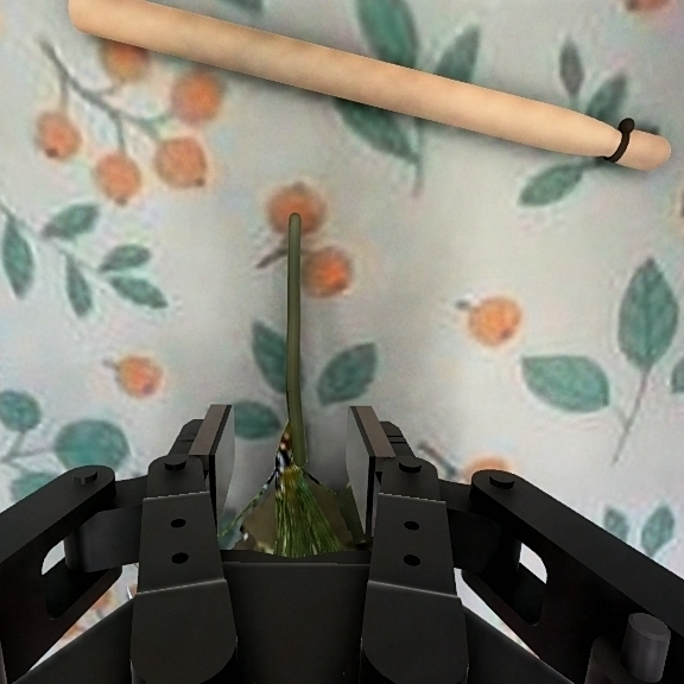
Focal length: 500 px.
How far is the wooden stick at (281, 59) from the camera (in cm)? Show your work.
Physical size ≈ 23.1 cm
Edges: (69, 8), (669, 153)
Size in the image = √((669 − 69)² + (153 − 8)²) = 617 px
Depth = focal length × physical size / size in the image = 500 × 23.1 / 617 = 18.7 cm
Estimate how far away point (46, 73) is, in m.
0.204
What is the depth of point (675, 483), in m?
0.240
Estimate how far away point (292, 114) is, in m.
0.205
